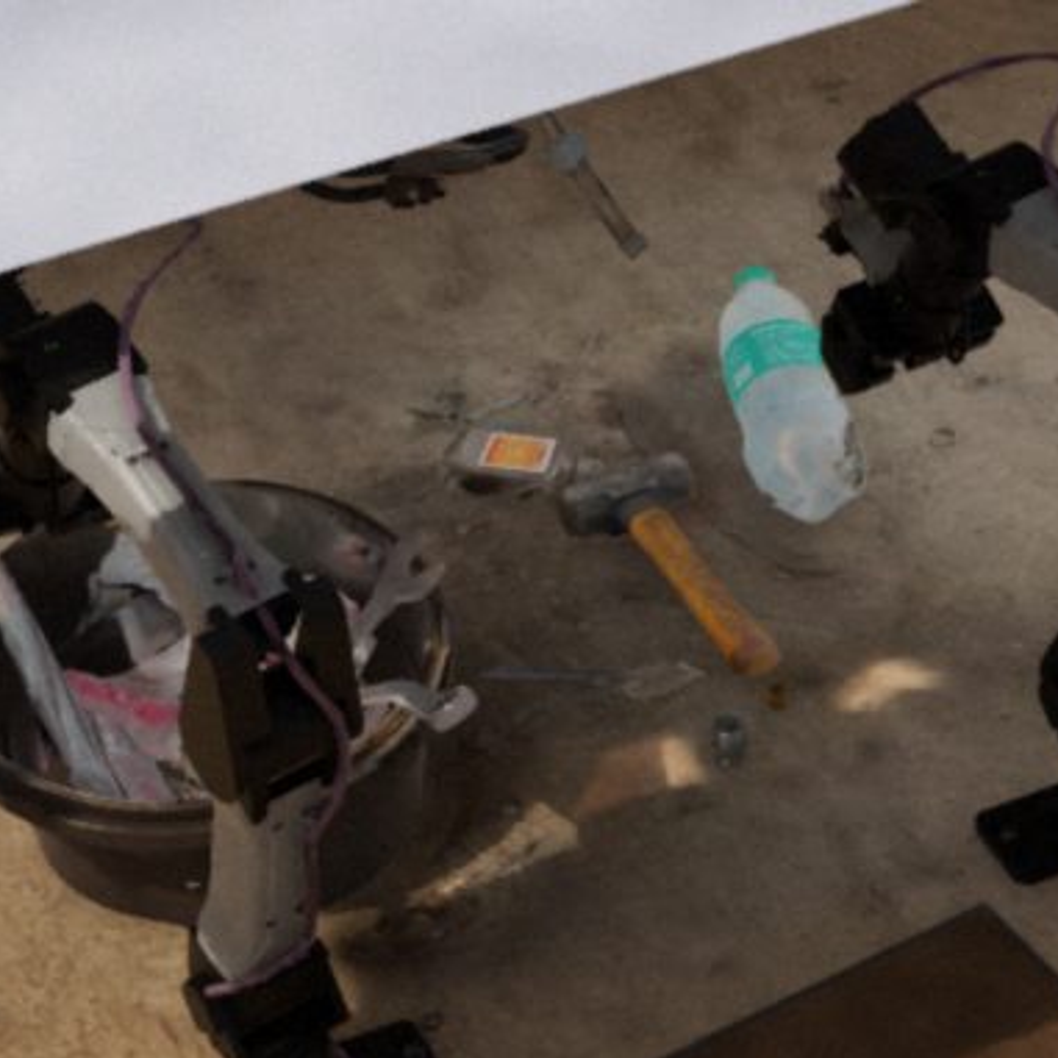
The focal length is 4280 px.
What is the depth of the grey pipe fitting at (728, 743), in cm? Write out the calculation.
Real size ≈ 3.7 cm
Edges: (728, 716), (728, 769)
Size in the image = 769 - 716 = 53 px
Distance from the camera = focal length × real size / size in the image = 4280 × 3.7 / 53 = 298.8 cm
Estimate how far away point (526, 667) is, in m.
3.126
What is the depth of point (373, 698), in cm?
289.4
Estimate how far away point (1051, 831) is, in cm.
294.0
